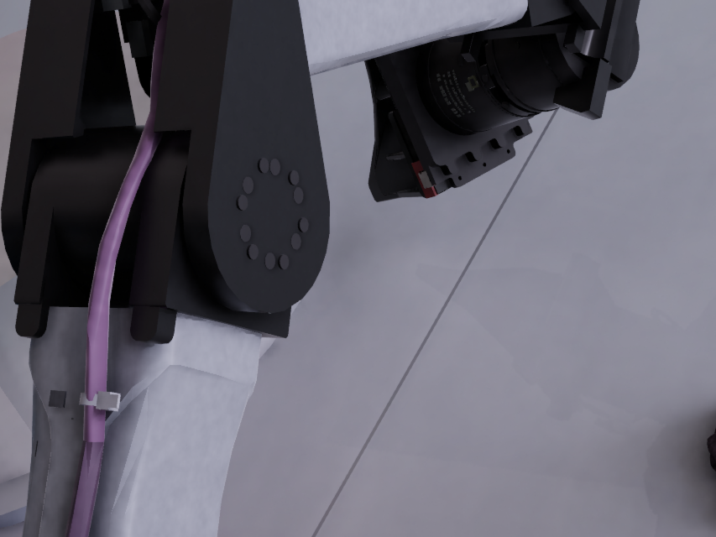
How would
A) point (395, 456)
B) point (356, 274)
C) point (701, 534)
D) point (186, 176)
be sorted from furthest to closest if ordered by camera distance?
point (356, 274)
point (395, 456)
point (701, 534)
point (186, 176)

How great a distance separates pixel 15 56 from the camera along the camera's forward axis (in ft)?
3.37

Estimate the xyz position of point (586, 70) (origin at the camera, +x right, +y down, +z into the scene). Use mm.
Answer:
(107, -93, 720)

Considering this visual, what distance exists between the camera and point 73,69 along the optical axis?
506 millimetres

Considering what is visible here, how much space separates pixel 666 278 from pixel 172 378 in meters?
0.39

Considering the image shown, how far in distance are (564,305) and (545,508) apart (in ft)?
0.44

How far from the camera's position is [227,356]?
0.49 metres

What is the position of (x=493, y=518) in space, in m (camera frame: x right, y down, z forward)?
(0.064, 0.119, 0.727)

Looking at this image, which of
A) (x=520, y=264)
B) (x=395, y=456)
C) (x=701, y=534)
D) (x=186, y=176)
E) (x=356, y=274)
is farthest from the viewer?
(x=356, y=274)

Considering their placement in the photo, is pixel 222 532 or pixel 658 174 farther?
pixel 658 174

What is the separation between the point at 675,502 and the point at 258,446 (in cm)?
24.5

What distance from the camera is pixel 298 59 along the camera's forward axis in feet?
1.64

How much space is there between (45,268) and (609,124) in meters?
0.49

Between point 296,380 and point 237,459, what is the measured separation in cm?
5.8

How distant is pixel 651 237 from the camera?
0.82m

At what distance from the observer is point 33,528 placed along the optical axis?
48.5cm

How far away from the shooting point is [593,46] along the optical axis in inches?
28.38

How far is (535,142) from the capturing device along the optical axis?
927 millimetres

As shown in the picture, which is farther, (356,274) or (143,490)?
(356,274)

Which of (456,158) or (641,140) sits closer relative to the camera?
(456,158)

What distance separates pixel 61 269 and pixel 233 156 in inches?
2.95

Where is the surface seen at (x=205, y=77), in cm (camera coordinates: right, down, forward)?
(-4.7, -5.9, 47.2)

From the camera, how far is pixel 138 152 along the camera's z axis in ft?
1.58
